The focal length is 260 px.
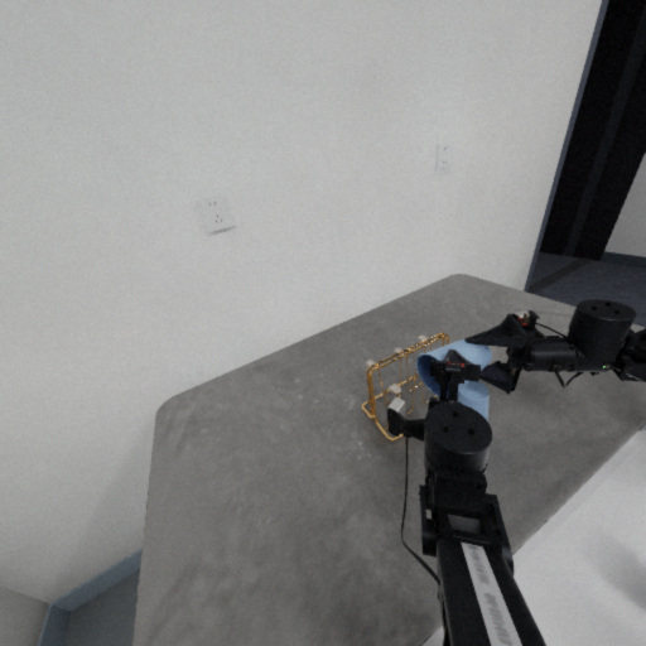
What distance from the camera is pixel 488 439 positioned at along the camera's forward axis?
0.247m

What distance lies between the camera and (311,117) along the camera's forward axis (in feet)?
2.373

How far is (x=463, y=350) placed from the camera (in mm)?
432

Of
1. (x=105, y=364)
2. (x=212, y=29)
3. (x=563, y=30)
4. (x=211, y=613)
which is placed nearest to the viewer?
(x=211, y=613)

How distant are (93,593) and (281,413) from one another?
1.212 meters

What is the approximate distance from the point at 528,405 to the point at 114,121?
1.138 m

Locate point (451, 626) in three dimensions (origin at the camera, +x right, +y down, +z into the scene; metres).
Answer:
(0.079, 0.186, 0.157)

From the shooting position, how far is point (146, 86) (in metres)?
0.553

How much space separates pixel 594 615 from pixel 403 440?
33.0 cm

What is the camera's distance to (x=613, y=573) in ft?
1.218

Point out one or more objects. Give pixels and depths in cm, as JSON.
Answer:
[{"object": "gold cup rack", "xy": [440, 336], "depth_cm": 61.7}]

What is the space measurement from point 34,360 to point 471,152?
1.600 metres

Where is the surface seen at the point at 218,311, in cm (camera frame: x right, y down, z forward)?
(-33.4, -3.8, 82.2)

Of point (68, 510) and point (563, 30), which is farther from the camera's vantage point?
point (563, 30)

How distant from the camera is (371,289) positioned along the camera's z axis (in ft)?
3.571

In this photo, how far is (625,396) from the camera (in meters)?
0.593

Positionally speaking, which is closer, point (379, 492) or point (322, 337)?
point (379, 492)

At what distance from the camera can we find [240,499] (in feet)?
1.803
